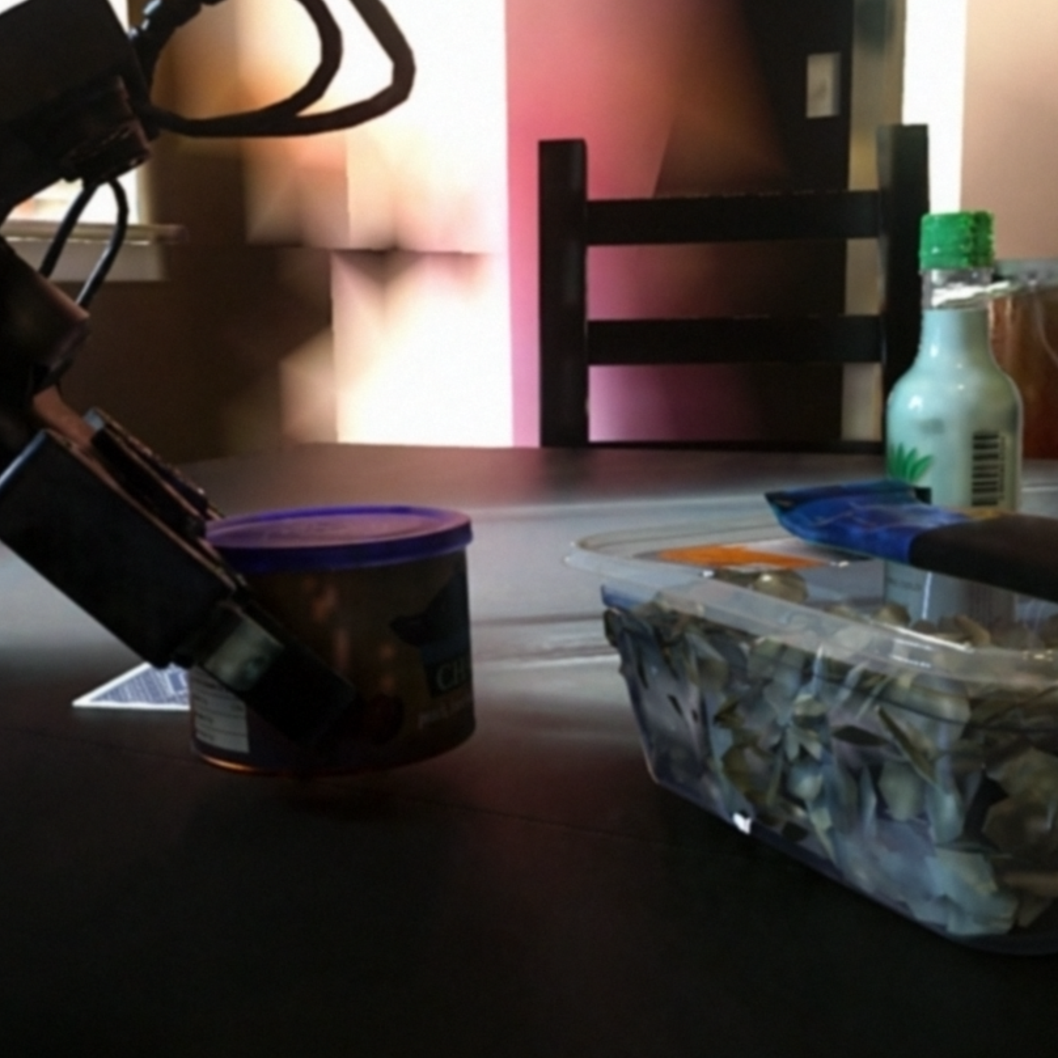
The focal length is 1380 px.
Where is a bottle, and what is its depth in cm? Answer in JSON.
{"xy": [936, 427], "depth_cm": 49.1}
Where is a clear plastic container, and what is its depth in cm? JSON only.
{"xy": [953, 824], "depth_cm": 28.1}
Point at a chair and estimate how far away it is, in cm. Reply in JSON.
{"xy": [836, 345], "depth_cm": 142.8}
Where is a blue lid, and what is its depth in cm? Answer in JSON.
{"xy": [263, 540], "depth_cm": 39.1}
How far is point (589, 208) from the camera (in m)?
1.483
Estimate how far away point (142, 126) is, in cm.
41.8
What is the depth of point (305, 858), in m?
0.352
